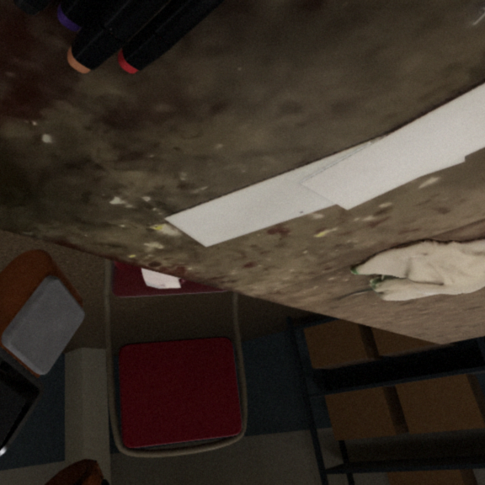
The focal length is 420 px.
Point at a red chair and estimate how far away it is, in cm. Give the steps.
Position in the image: (198, 407)
Endpoints: (106, 359), (242, 352)
Size in the image = √((242 − 106)² + (359 − 352)²) = 136 px
Actual size ≈ 44.1 cm
Depth = focal length × actual size / size in the image = 420 × 44.1 / 136 = 136.2 cm
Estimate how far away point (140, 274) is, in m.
1.165
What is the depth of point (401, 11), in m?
0.217
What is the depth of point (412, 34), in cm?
23.2
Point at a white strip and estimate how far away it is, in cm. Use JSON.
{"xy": [432, 141], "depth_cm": 32.3}
